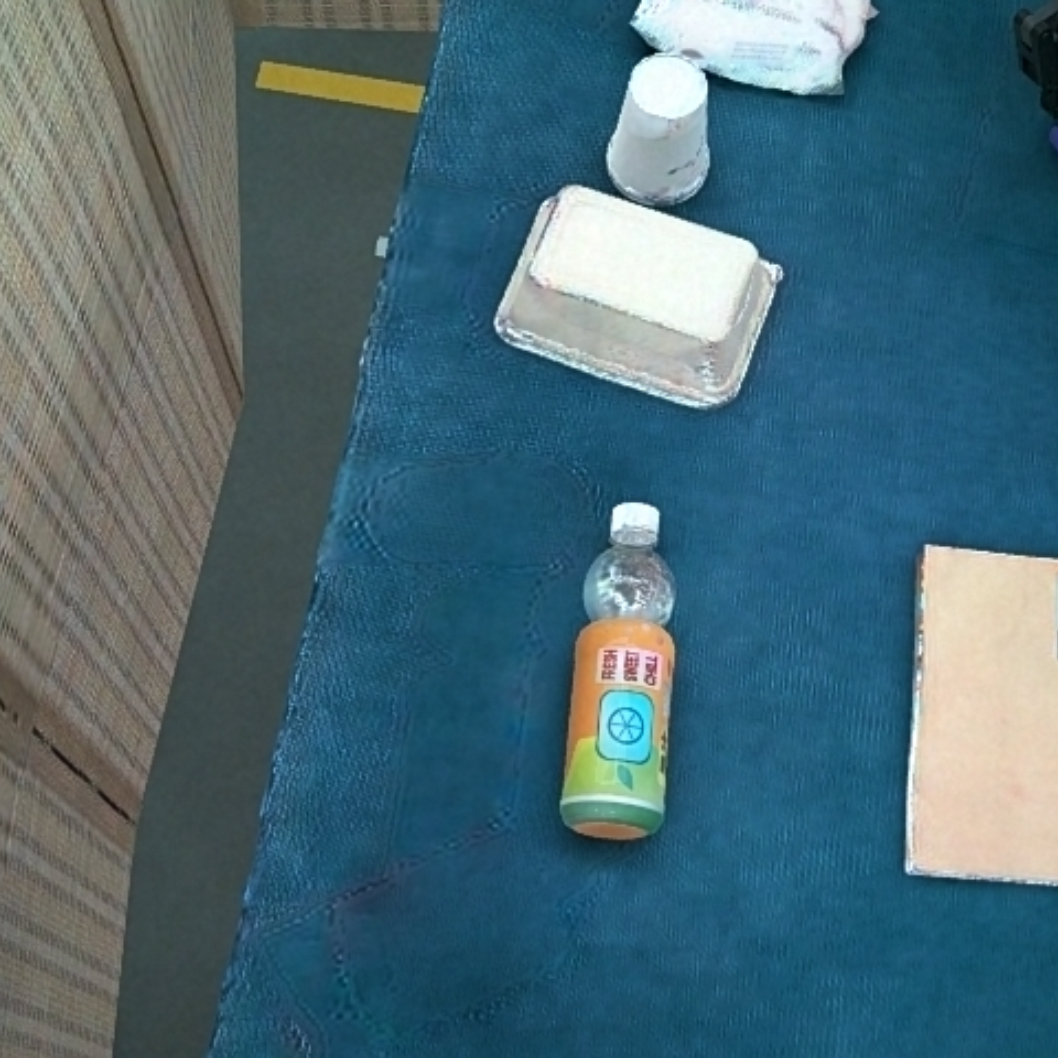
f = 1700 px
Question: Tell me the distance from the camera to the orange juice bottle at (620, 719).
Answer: Around 1010 millimetres.

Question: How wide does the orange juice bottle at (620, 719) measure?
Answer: It's about 60 millimetres across.

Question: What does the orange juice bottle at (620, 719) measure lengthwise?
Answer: Around 192 millimetres long.

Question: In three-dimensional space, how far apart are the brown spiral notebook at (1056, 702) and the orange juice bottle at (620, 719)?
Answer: About 283 millimetres.

